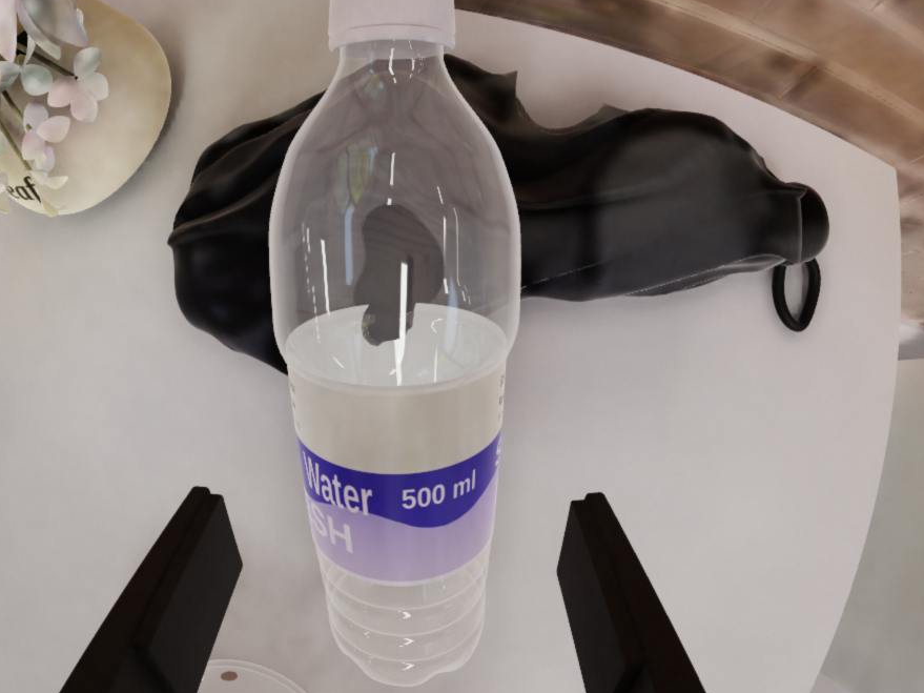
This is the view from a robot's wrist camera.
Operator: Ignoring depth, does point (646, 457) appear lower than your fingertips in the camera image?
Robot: No.
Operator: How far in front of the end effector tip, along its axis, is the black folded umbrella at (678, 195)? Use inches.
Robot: Approximately 3.5in.
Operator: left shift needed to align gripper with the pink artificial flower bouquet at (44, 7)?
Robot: yes
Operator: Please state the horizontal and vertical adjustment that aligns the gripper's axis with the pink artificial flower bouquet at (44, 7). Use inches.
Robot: You'd move 3.9in to the left and 4.9in up.
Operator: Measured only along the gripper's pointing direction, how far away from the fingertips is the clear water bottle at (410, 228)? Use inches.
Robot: Approx. 0.8in.
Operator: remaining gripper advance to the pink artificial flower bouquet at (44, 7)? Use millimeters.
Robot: Looks like 41mm.
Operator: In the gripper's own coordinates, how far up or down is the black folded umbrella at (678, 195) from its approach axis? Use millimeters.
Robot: You'd move 63mm up.
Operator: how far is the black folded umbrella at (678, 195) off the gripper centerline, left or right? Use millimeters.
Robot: Approximately 94mm to the right.
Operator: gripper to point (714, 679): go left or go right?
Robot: Going by the photo, right.
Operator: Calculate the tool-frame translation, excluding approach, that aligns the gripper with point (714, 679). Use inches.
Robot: Move the gripper 6.3in to the right and 6.9in down.
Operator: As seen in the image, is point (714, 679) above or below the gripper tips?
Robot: In the image, point (714, 679) is below the gripper tips.
